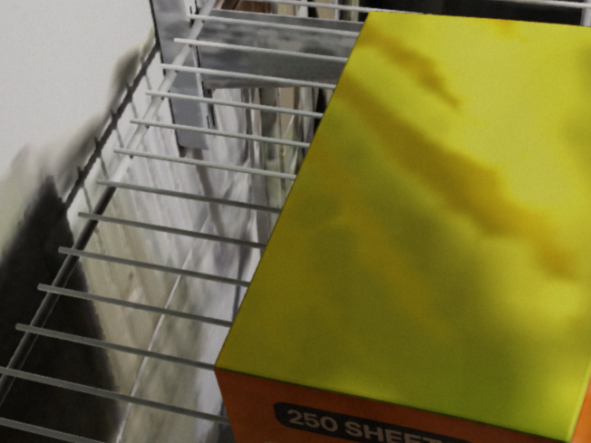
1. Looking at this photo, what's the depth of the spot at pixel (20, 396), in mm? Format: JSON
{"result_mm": 544}
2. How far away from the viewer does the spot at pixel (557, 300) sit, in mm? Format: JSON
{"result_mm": 291}
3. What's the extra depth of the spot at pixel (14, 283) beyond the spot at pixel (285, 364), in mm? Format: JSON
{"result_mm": 226}
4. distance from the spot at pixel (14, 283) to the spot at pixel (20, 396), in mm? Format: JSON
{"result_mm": 72}
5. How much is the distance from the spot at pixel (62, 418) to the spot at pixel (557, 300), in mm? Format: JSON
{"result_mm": 398}
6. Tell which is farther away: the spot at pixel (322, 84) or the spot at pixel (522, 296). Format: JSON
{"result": "spot at pixel (322, 84)"}
